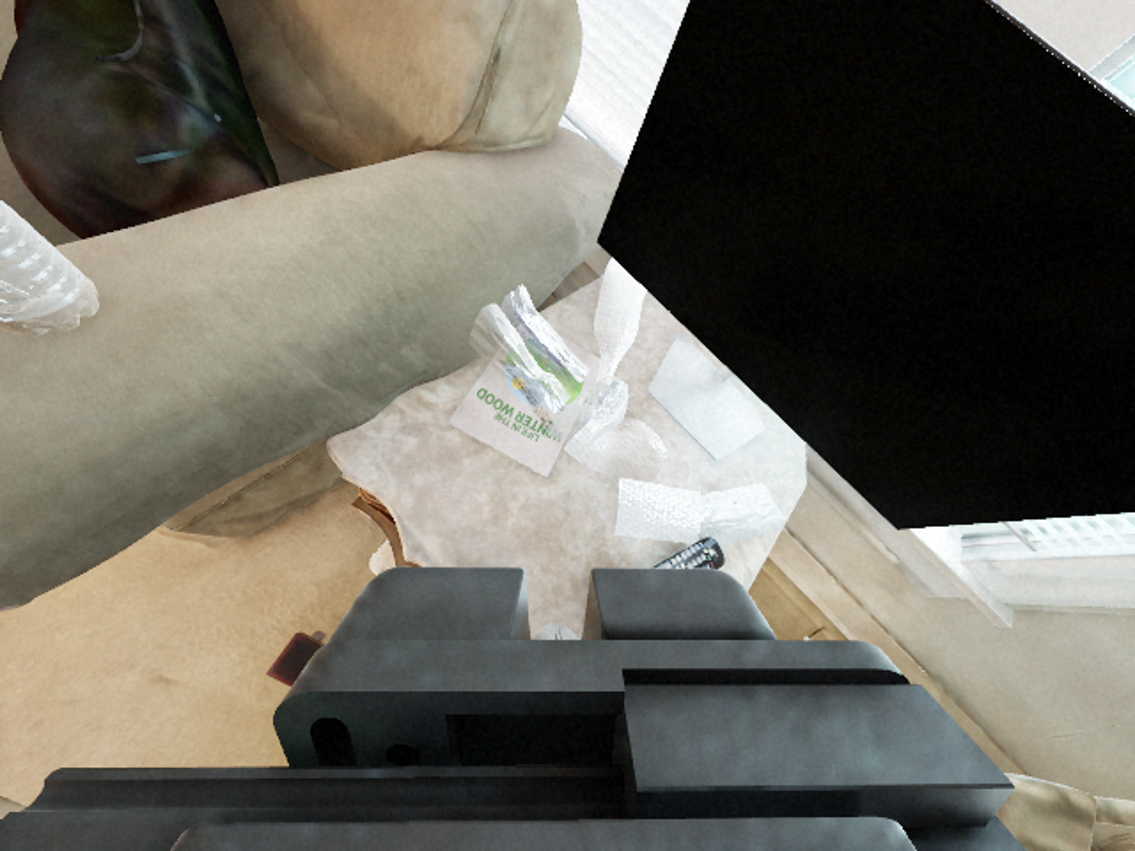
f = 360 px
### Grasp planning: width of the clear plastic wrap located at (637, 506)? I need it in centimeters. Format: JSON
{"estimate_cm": 7.6}

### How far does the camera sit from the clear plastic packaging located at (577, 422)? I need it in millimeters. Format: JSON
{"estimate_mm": 453}

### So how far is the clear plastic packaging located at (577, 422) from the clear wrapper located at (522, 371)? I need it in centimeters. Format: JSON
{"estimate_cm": 10.2}

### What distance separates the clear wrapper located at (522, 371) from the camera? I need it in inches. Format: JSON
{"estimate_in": 18.6}

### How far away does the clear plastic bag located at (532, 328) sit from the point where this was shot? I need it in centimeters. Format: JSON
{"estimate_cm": 48.7}

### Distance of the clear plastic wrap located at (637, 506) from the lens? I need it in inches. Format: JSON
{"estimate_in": 19.6}

